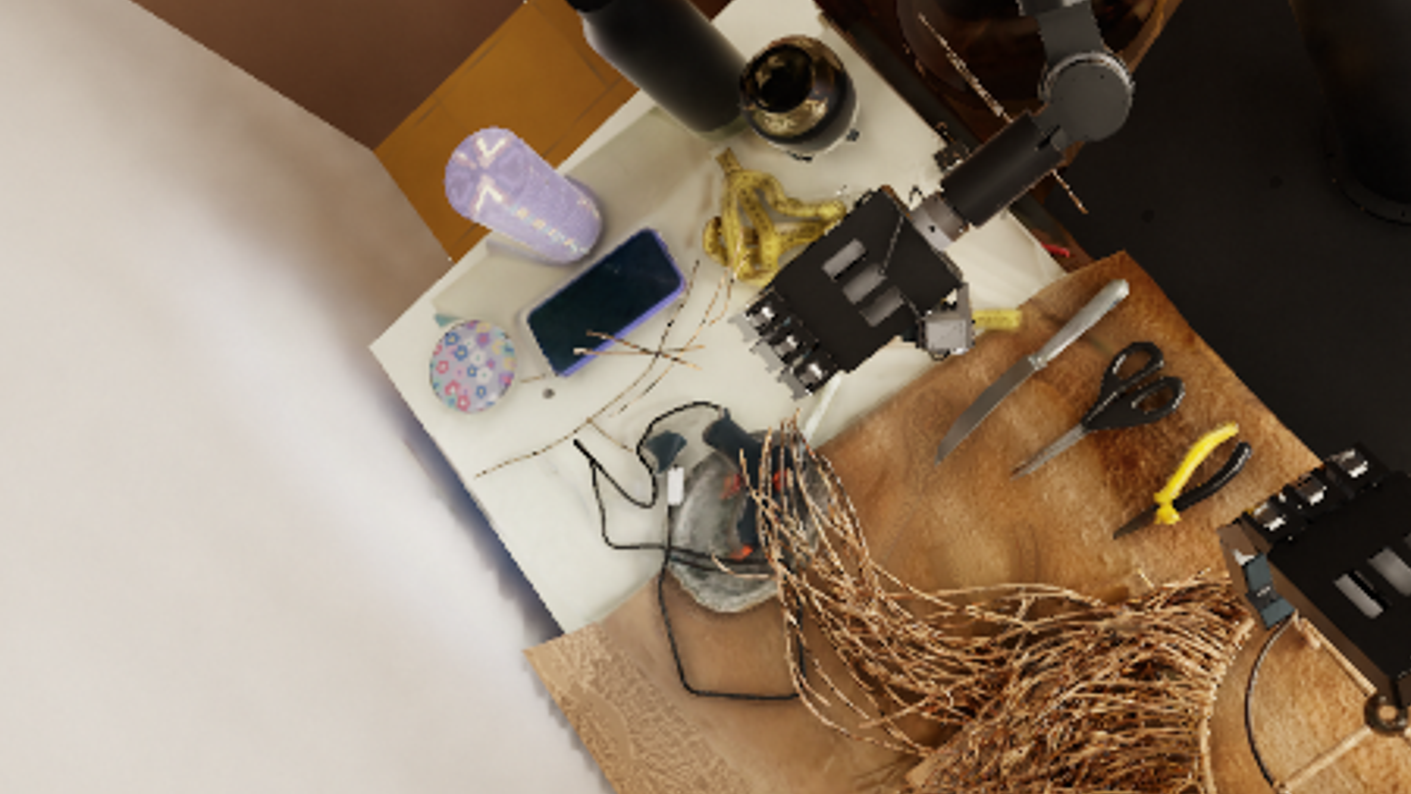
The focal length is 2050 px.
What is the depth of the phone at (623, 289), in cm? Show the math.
True size ≈ 15.9 cm
Edge pixels: (543, 348), (672, 254)
Apparent size = sqrt((672 - 543)^2 + (348 - 254)^2) = 160 px
Depth = focal length * true size / apparent size = 2050 * 15.9 / 160 = 203.7 cm
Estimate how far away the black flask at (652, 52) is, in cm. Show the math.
True size ≈ 8.6 cm
Edge pixels: (627, 78), (695, 9)
Apparent size = sqrt((695 - 627)^2 + (78 - 9)^2) = 97 px
Depth = focal length * true size / apparent size = 2050 * 8.6 / 97 = 181.8 cm
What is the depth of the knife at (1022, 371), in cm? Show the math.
True size ≈ 21.6 cm
Edge pixels: (937, 448), (1125, 279)
Apparent size = sqrt((1125 - 937)^2 + (448 - 279)^2) = 253 px
Depth = focal length * true size / apparent size = 2050 * 21.6 / 253 = 175.0 cm
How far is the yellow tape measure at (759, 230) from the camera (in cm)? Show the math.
True size ≈ 10.1 cm
Edge pixels: (738, 278), (780, 185)
Apparent size = sqrt((780 - 738)^2 + (278 - 185)^2) = 102 px
Depth = focal length * true size / apparent size = 2050 * 10.1 / 102 = 203.0 cm
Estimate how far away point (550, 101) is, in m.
2.906
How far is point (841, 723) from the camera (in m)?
1.798
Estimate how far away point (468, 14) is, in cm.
291.4
